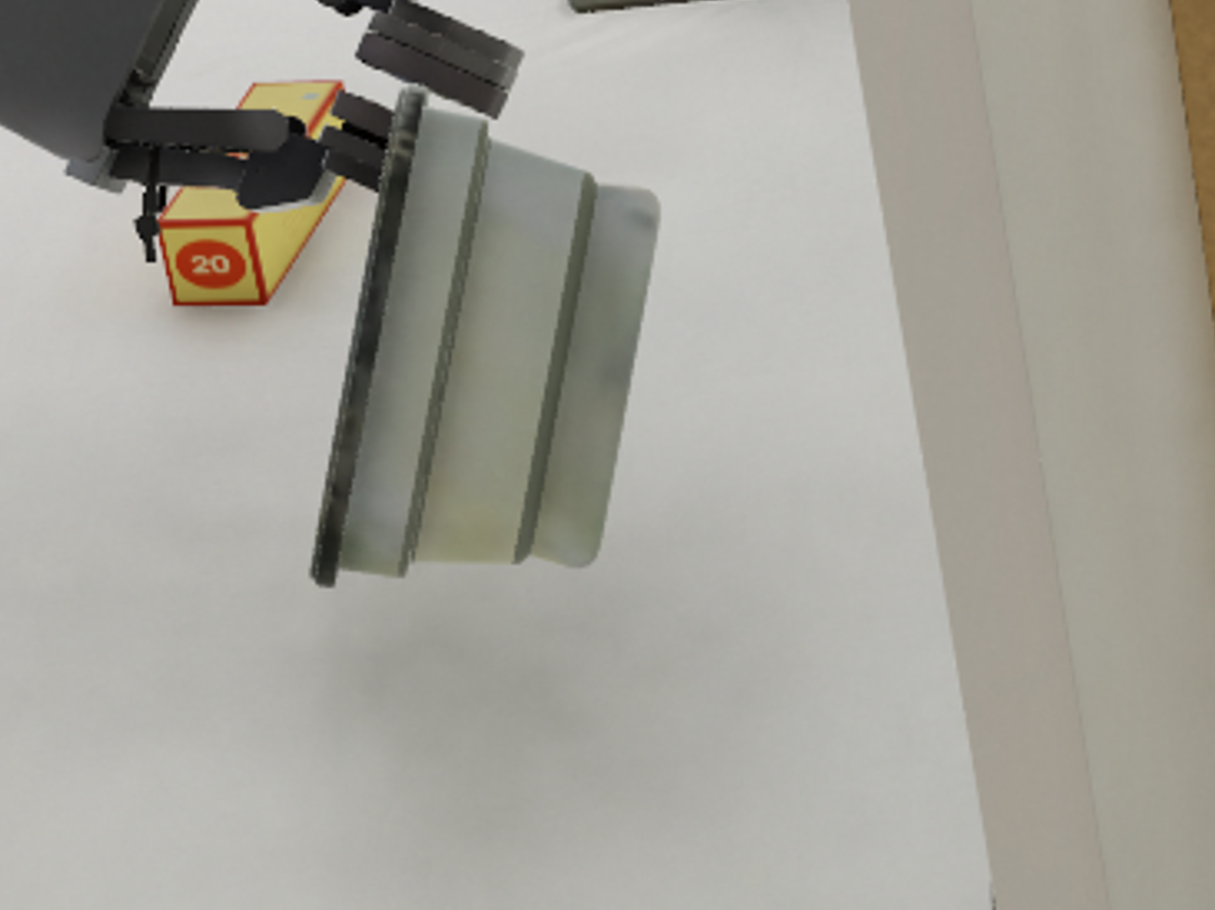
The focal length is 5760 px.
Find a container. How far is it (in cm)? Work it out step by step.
Pixel: (459, 400)
Edges: (453, 564), (529, 150)
Apparent size = sqrt((529 - 453)^2 + (564 - 150)^2) = 421 px
Real size ≈ 9.1 cm
Distance = focal length * real size / apparent size = 5760 * 9.1 / 421 = 124.5 cm
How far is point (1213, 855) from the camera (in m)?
1.116
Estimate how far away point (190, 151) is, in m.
1.323
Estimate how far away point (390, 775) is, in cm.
132.7
